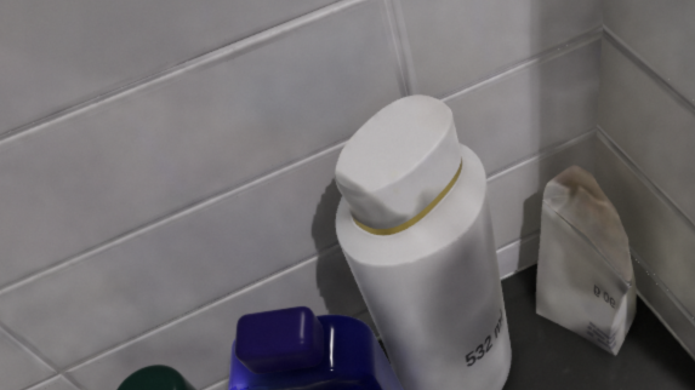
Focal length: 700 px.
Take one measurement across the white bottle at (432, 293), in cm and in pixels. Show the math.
Actual span ≈ 7.1 cm
Endpoints: (372, 319), (498, 266)
Apparent span = √((498 − 372)² + (319 − 266)²) = 137 px
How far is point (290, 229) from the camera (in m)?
0.38
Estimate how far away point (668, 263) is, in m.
0.43
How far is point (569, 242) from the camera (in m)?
0.43
